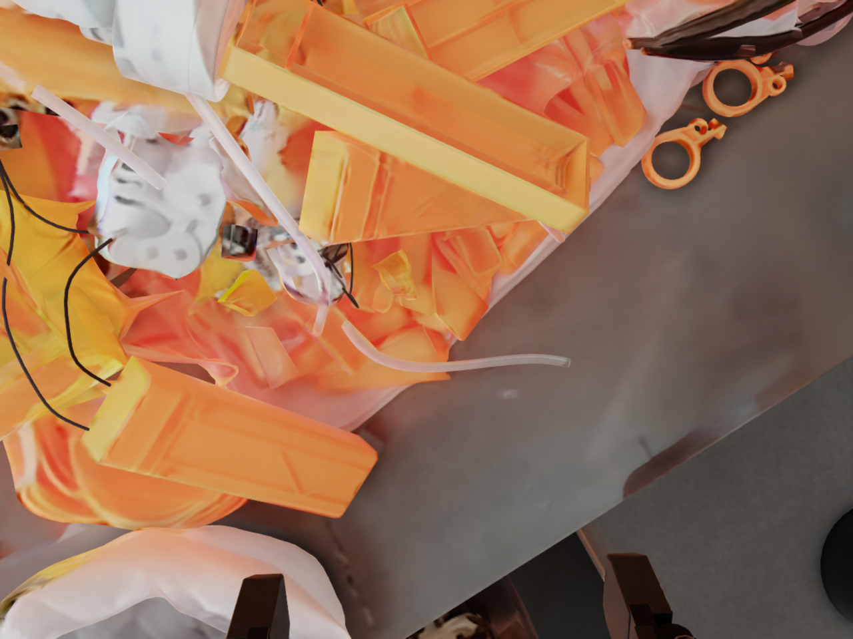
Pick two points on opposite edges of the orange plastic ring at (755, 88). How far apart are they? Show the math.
True size ~ 3.4 cm
Edge pixels: (702, 88), (784, 88)
Size in the image = 784 - 702 = 82 px
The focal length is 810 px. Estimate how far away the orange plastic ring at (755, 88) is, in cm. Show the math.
Distance = focal length * true size / size in the image = 810 * 3.4 / 82 = 33.6 cm
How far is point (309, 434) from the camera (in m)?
0.29
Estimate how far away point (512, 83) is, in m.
0.30
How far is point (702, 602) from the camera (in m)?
0.78
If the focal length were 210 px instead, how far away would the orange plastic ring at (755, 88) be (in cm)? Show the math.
Distance = focal length * true size / size in the image = 210 * 3.4 / 82 = 8.7 cm
